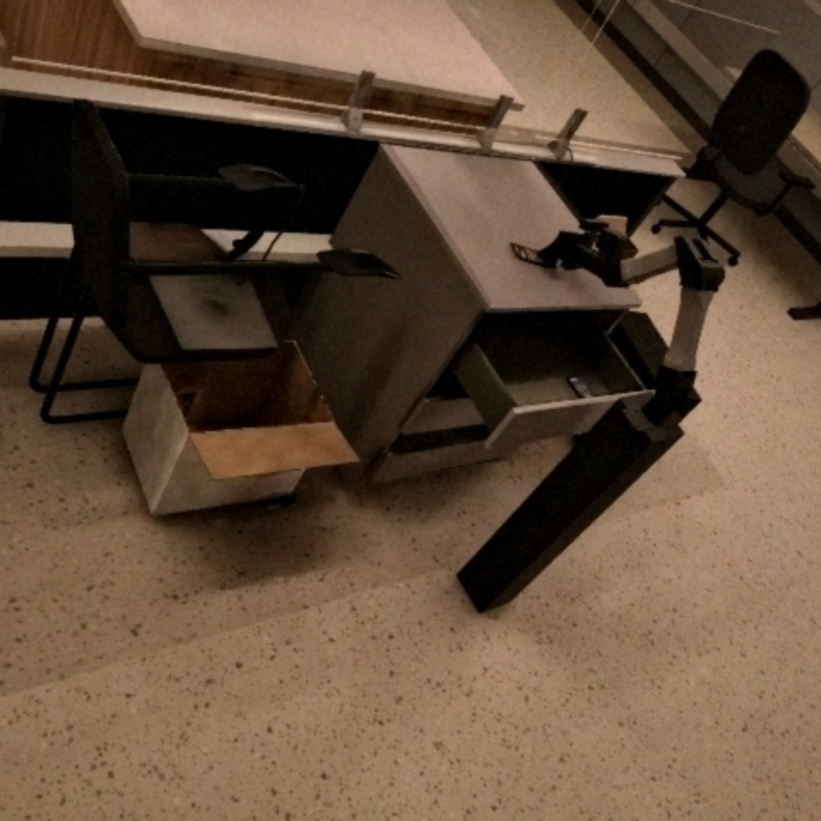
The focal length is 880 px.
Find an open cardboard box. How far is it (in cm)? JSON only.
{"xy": [252, 450], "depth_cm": 214.0}
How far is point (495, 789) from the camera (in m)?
2.30
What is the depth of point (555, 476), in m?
2.35
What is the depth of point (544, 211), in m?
2.63
